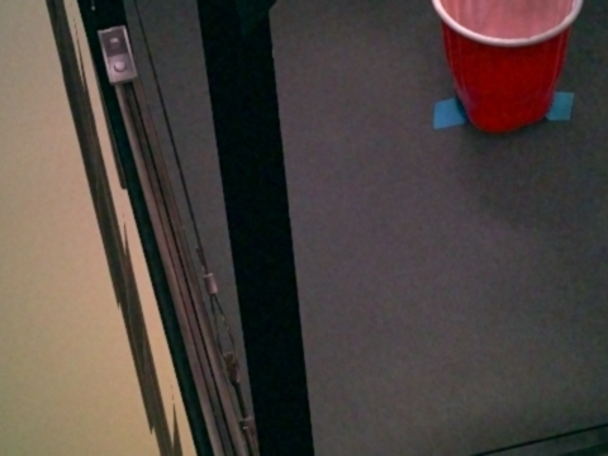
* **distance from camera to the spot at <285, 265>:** 0.7 meters.
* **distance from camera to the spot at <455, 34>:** 1.3 meters.
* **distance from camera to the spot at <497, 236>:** 1.3 meters.
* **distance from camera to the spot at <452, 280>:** 1.3 meters.
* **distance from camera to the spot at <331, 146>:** 1.4 meters.
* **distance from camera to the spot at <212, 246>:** 1.3 meters.
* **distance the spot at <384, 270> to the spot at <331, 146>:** 0.1 meters.
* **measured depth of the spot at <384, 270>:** 1.3 meters.
